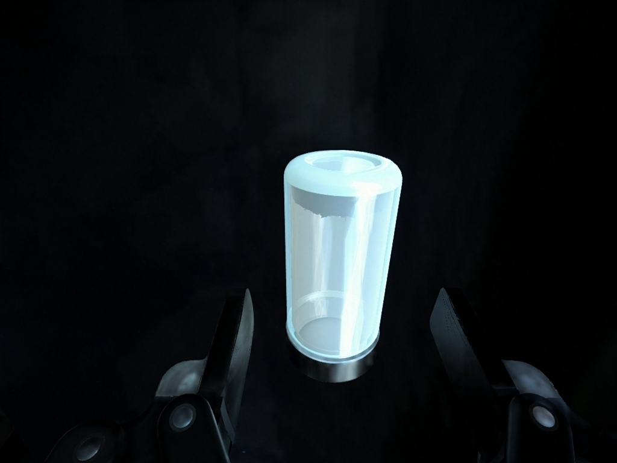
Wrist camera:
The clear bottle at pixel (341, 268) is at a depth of 10.7 cm.
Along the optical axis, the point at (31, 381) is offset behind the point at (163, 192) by 5.7 cm.
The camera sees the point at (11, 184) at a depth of 13.6 cm.
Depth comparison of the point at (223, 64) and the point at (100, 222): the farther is the point at (100, 222).
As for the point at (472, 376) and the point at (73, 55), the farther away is the point at (73, 55).
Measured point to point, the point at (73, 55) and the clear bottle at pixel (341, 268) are 12.5 cm apart.
